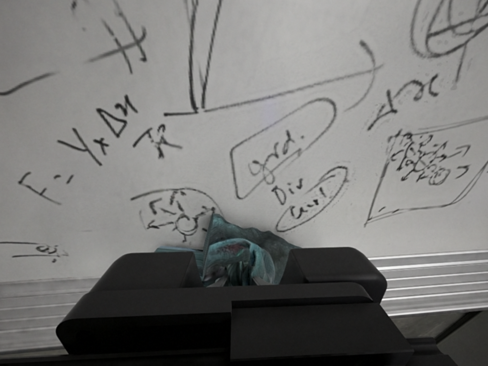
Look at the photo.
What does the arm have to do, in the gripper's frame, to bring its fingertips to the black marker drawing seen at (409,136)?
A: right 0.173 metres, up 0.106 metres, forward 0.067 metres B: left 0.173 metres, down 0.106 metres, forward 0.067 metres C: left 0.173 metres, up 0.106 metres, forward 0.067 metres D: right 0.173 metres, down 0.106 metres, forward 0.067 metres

A

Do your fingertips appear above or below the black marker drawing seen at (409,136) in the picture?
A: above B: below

B

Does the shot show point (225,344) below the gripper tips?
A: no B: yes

B

